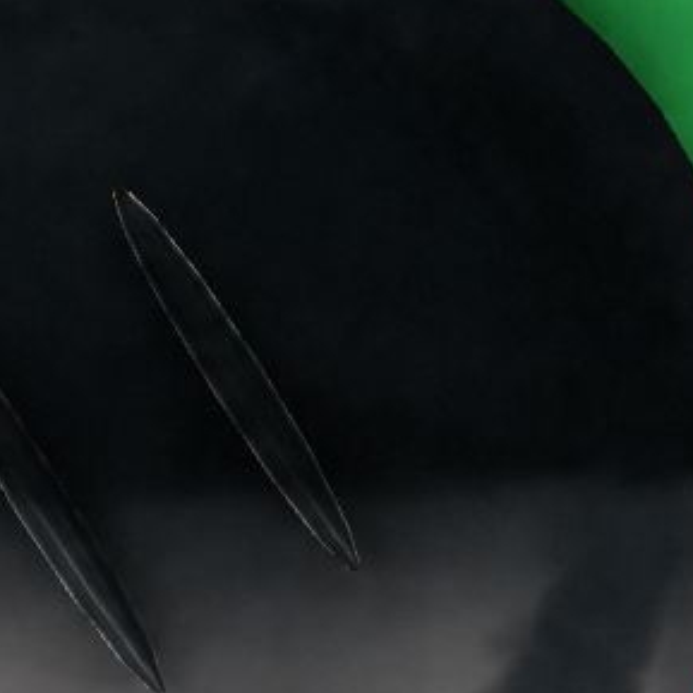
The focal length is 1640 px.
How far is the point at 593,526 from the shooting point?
0.111 m

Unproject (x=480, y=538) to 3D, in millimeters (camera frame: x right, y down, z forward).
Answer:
(9, 13, 110)

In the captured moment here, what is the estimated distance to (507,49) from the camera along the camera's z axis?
110 mm

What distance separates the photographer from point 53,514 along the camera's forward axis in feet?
0.340

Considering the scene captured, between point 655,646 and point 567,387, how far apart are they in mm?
18

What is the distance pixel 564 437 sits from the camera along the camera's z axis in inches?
4.37

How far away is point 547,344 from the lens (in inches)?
4.37

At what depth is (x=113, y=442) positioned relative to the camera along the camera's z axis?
0.348 ft

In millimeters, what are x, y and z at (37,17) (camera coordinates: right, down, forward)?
(-21, -22, 108)

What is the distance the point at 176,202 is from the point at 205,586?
0.083 ft

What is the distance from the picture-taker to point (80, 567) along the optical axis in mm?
104

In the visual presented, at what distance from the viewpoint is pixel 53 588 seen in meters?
0.106

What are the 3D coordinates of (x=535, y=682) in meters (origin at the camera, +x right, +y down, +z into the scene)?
(0.012, 0.022, 0.110)

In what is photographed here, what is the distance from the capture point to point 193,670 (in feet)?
0.350
